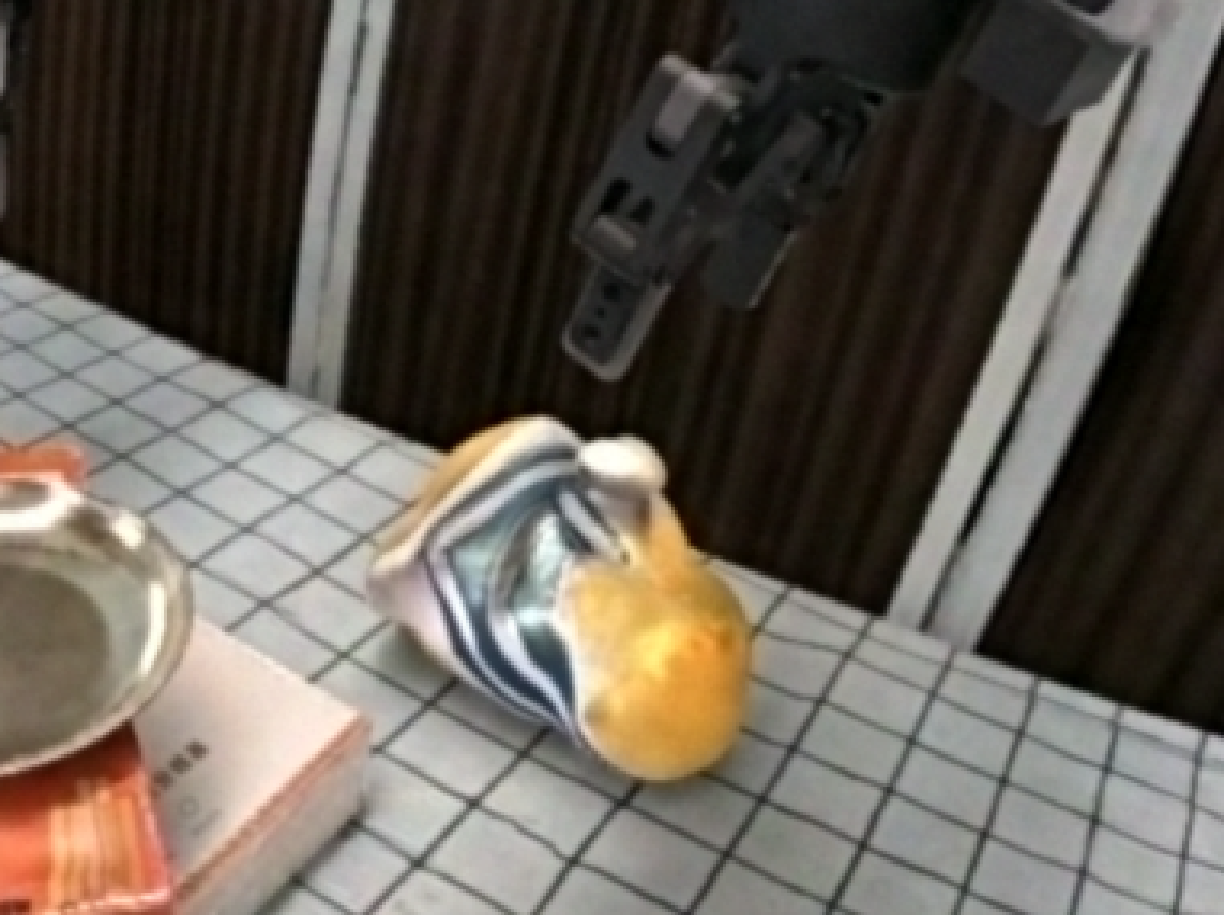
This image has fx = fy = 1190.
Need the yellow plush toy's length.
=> 156 mm.
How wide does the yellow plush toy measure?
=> 105 mm.
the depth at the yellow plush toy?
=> 445 mm.
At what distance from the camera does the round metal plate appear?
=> 339 mm.
